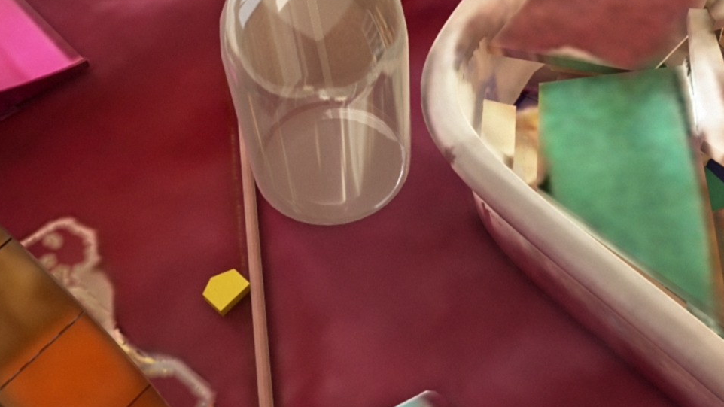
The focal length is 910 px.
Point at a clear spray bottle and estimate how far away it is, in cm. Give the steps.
Position in the image: (321, 102)
Endpoints: (232, 100), (409, 74)
Apparent span = √((409 - 232)² + (100 - 74)²) = 179 px
Actual span ≈ 5.5 cm
Distance = focal length · actual span / apparent span = 910 · 5.5 / 179 = 28.0 cm
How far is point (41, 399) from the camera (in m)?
0.18
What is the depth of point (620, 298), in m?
0.23
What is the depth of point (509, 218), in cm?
24.6
